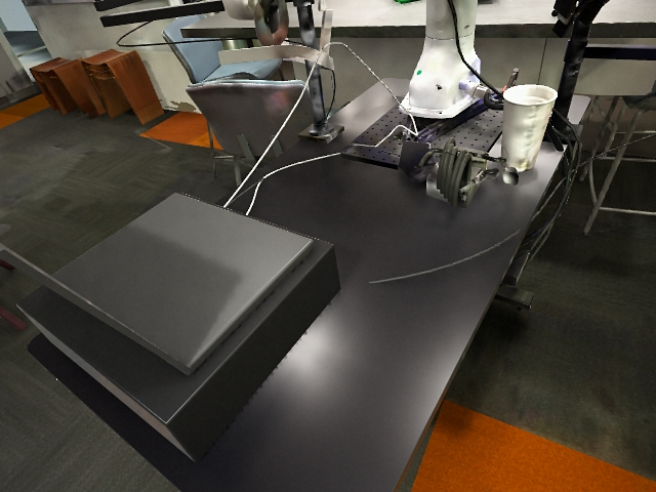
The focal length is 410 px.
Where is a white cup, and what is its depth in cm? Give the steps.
Position in the image: (537, 109)
Edges: (503, 119), (544, 133)
Size in pixels = √((544 − 503)² + (133 − 119)²) = 43 px
Actual size ≈ 7.8 cm
Depth = focal length × actual size / size in pixels = 410 × 7.8 / 43 = 74.4 cm
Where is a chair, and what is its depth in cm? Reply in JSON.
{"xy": [593, 214], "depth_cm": 180.2}
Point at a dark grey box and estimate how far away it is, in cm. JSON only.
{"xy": [183, 303], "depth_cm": 51.6}
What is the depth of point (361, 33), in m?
1.442
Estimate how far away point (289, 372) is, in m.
0.550
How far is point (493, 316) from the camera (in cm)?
161.2
